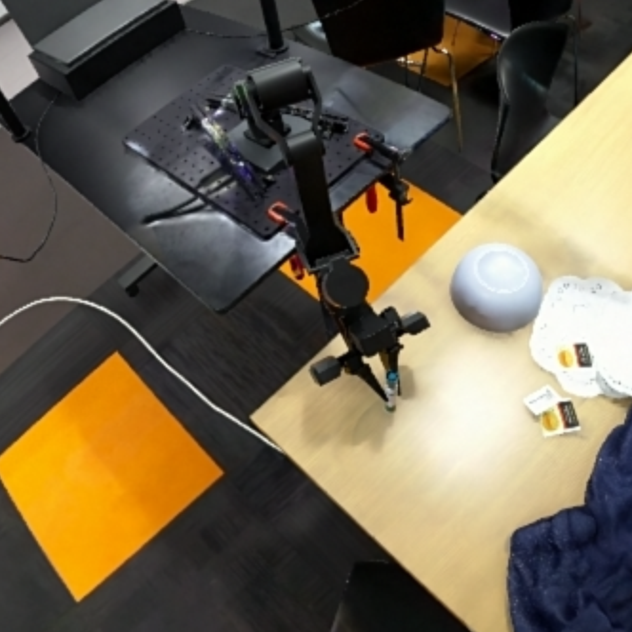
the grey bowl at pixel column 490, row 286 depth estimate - 0.937 metres
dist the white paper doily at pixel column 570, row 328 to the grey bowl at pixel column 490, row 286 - 0.169 metres
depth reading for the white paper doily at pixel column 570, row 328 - 0.950 metres
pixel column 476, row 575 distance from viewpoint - 0.762 metres
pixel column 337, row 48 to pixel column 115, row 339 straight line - 1.252 metres
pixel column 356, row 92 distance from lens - 1.113 metres
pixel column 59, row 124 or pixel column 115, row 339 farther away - Pixel column 115, row 339
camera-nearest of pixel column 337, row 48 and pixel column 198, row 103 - Pixel column 198, row 103
